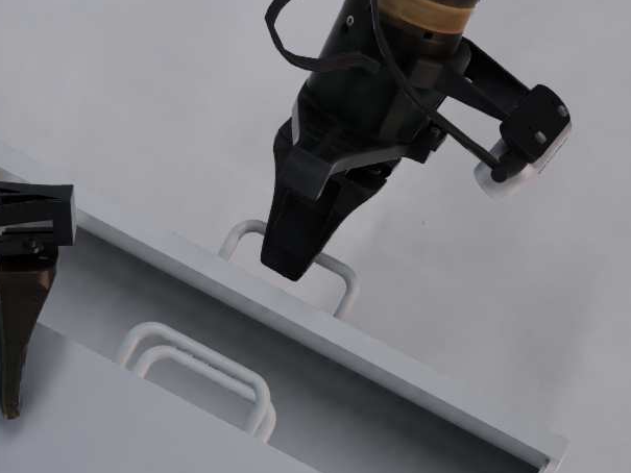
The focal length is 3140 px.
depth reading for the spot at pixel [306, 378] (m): 1.54
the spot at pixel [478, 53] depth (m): 1.49
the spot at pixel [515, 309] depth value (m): 1.65
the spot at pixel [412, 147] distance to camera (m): 1.48
